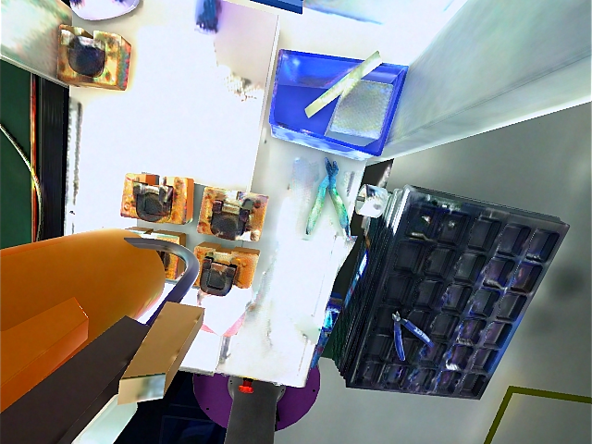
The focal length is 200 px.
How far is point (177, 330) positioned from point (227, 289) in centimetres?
21.3

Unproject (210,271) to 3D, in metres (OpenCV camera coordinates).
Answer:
(-0.119, 0.069, 0.284)

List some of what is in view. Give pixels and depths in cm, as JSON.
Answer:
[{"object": "orange jig", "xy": [218, 260], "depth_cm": 28.4}, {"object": "thin reddish-brown strip", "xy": [32, 117], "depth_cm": 29.7}]

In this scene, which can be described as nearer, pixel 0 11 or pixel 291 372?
pixel 0 11

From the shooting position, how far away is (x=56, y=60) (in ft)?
0.92

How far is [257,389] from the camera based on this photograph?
786 millimetres

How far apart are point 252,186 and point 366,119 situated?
0.19 metres

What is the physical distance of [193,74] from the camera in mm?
278

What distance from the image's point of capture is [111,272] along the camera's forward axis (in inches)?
4.34

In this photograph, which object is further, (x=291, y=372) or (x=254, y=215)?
(x=291, y=372)

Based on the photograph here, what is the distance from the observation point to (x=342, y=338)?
0.53 m

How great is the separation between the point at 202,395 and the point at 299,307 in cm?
91.0

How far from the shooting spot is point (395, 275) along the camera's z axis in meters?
0.42

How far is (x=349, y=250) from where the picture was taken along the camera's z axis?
0.35 m

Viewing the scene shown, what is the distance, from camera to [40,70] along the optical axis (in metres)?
0.27

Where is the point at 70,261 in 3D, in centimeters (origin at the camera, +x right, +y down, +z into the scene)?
(-10.8, 1.9, 9.8)

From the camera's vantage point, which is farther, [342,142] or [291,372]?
[291,372]

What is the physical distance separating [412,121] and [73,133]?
0.47 m
